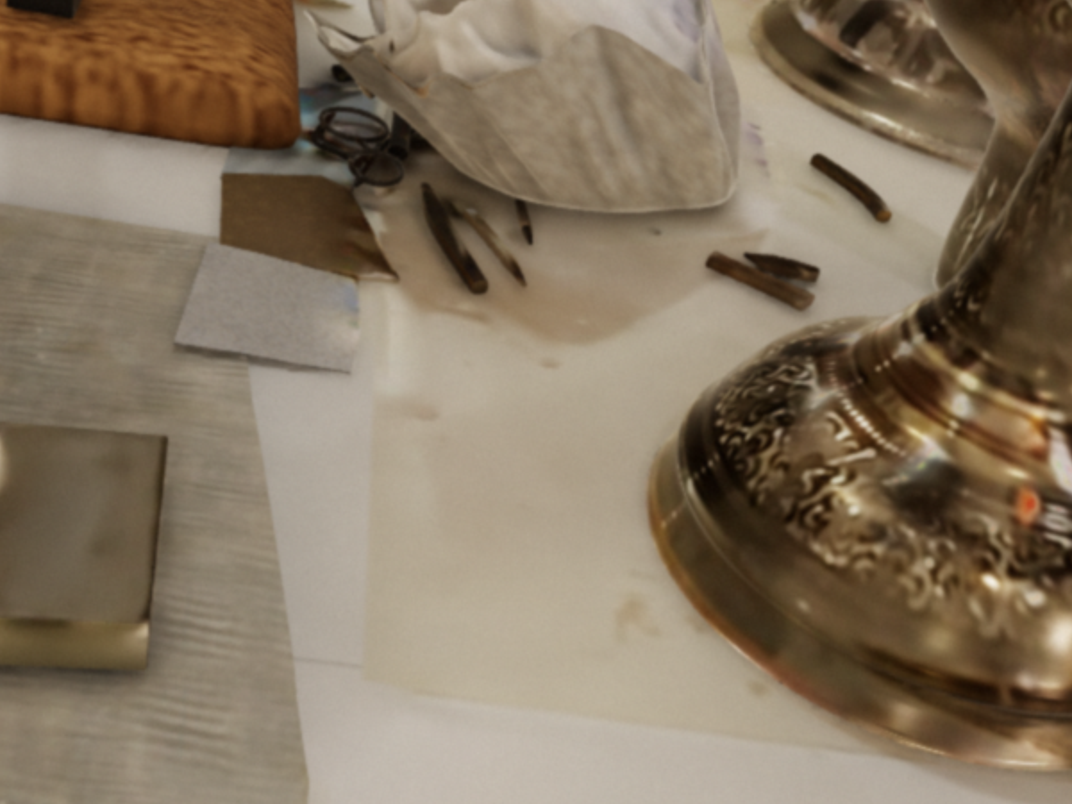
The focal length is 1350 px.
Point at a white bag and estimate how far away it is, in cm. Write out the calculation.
Pixel: (592, 72)
Endpoints: (323, 46), (723, 46)
Apparent size = 723 - 323 = 400 px
Real size ~ 22.4 cm
Distance = focal length * real size / apparent size = 1350 * 22.4 / 400 = 75.6 cm
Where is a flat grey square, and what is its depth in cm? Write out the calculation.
Pixel: (302, 308)
Endpoints: (191, 292), (360, 332)
Apparent size = sqrt((360 - 191)**2 + (332 - 292)**2) = 174 px
Real size ~ 8.5 cm
Distance = focal length * real size / apparent size = 1350 * 8.5 / 174 = 65.9 cm
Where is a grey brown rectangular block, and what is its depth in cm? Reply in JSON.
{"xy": [24, 599], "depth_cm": 45.7}
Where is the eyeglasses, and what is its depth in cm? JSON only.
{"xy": [370, 172], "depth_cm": 77.9}
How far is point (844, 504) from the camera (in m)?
0.515
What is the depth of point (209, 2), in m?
0.852
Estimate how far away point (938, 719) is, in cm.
51.4
